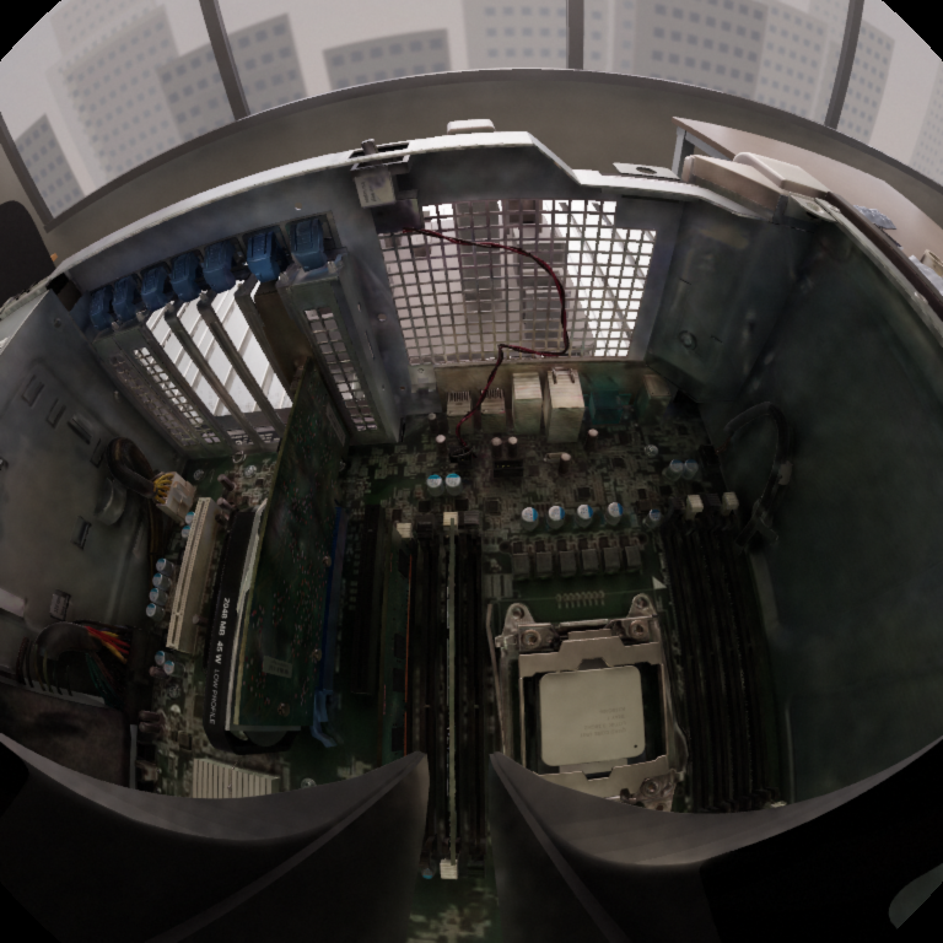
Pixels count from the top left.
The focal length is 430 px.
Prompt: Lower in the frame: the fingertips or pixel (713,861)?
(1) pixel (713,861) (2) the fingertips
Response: (1)

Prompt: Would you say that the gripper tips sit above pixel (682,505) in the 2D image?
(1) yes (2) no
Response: (2)

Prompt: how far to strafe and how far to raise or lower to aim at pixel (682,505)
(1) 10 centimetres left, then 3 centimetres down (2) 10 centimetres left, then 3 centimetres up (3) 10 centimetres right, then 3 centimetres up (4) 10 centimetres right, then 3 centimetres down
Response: (3)

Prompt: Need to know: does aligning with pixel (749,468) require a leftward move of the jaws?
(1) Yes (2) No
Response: (2)

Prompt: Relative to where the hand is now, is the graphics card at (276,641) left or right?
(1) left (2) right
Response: (1)

